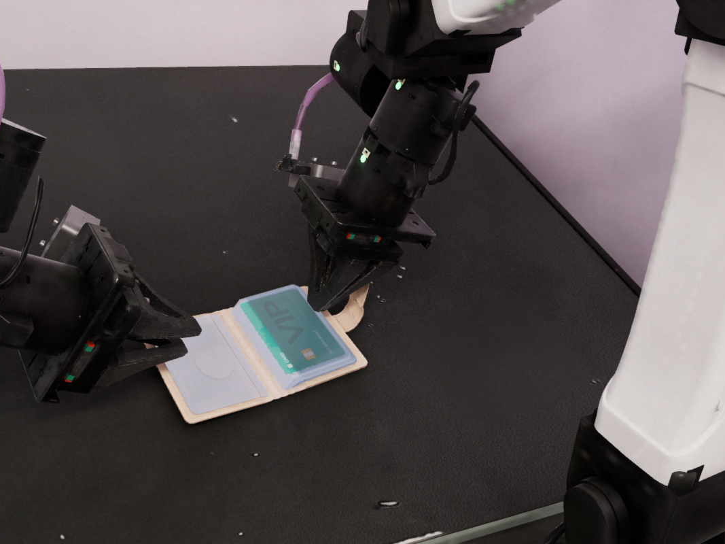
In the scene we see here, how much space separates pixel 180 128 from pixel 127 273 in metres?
0.430

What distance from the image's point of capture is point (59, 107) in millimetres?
827

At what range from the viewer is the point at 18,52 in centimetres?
87.4

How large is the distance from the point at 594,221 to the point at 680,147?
59.1 centimetres

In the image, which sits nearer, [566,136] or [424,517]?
[424,517]

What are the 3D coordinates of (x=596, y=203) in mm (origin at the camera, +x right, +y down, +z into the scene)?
(279, -81, 869)

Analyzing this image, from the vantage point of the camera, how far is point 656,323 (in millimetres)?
334

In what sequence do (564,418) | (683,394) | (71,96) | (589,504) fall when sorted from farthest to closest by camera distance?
(71,96) → (564,418) → (589,504) → (683,394)

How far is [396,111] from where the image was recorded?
0.504m

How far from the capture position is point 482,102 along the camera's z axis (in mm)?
1065

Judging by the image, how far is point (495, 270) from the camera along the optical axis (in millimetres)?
723

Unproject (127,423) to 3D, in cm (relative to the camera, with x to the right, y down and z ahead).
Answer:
(-16.6, 10.7, 51.6)

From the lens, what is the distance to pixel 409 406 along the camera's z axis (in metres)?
0.570

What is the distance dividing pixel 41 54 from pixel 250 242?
413 millimetres

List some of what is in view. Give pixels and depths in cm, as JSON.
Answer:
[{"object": "teal card", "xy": [256, 324], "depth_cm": 59.2}]

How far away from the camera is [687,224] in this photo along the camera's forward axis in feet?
1.012

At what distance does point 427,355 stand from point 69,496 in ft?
0.961

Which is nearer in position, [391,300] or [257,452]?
[257,452]
